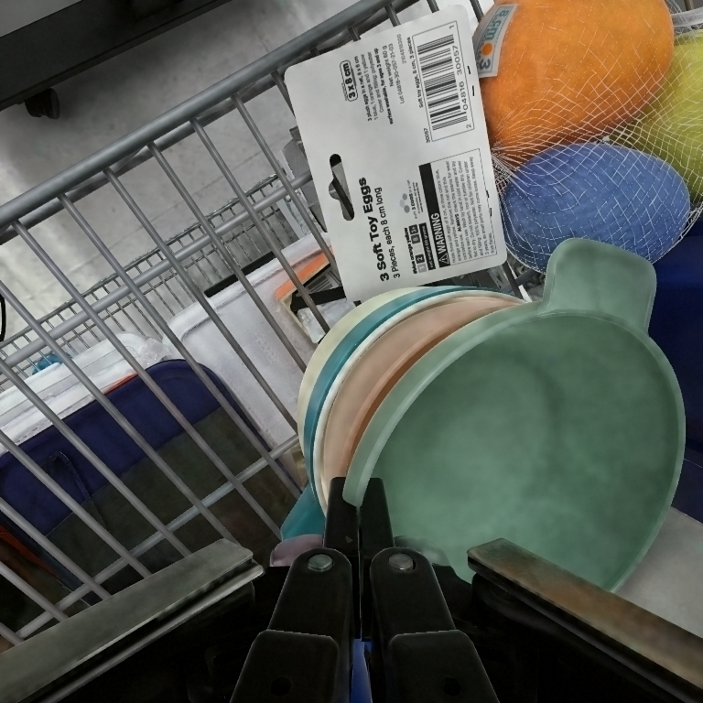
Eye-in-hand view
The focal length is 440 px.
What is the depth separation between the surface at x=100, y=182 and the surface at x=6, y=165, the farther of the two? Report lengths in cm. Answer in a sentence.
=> The surface at x=6, y=165 is 56.0 cm farther back.
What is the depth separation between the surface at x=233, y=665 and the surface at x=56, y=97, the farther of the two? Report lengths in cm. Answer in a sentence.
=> The surface at x=56, y=97 is 66.4 cm farther back.
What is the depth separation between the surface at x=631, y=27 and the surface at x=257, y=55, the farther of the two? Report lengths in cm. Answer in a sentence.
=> The surface at x=257, y=55 is 66.8 cm farther back.
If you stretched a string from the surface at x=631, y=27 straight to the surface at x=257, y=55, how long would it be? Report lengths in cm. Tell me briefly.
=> approx 84.9 cm
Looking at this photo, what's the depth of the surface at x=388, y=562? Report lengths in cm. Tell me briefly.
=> Estimated at 8.3 cm.
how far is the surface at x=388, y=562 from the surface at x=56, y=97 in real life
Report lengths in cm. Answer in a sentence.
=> They're about 95.1 cm apart.
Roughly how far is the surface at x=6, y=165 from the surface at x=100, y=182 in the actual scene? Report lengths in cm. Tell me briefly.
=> Close to 77.9 cm.
